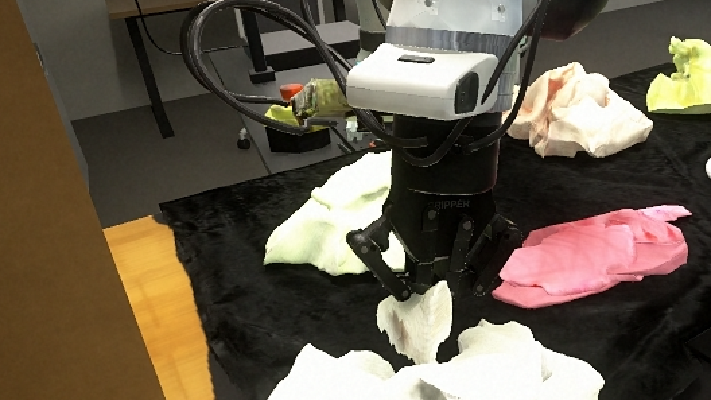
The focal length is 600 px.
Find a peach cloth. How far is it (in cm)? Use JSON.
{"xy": [571, 115], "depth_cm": 75.8}
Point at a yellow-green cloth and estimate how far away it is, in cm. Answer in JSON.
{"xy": [710, 86], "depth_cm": 86.1}
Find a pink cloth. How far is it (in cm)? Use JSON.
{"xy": [610, 251], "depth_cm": 56.2}
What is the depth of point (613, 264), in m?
0.548
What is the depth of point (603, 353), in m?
0.457
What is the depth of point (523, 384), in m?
0.307
